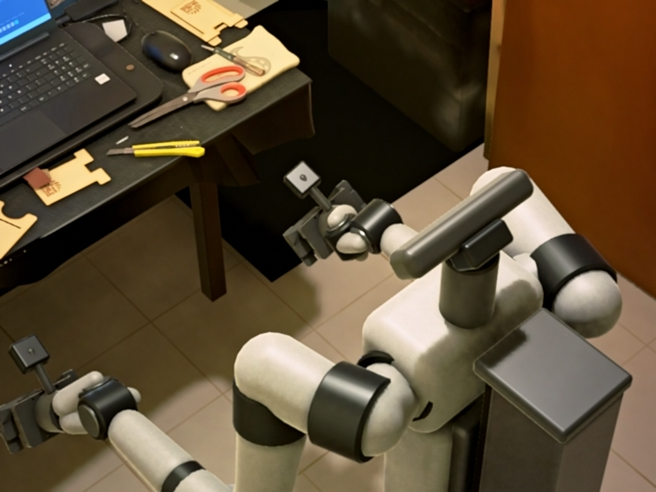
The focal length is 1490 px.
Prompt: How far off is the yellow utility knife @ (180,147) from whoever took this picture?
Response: Approx. 2.43 m

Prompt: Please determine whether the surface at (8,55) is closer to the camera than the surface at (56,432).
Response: No

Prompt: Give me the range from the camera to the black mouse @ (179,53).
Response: Approx. 2.55 m

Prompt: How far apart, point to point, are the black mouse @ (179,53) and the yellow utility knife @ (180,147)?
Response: Approx. 0.20 m

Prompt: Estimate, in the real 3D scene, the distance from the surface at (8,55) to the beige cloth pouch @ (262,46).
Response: Approx. 0.43 m

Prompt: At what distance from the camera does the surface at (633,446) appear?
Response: Approx. 2.92 m

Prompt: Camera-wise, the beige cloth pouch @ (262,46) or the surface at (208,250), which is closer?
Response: The beige cloth pouch @ (262,46)

